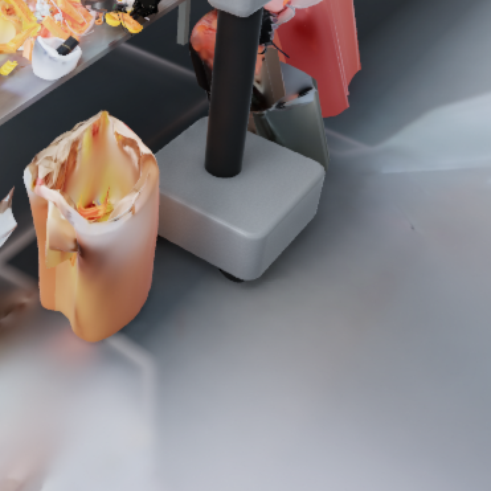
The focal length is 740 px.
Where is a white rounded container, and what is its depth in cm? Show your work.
Position in the image: (49, 66)
Endpoints: (31, 56), (77, 60)
Apparent size = sqrt((77 - 31)^2 + (60 - 56)^2) = 46 px
True size ≈ 12.7 cm
Distance from the camera = focal length * true size / apparent size = 740 * 12.7 / 46 = 204.3 cm
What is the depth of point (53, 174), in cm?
205.6
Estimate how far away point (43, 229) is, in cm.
213.7
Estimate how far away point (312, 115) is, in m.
2.677
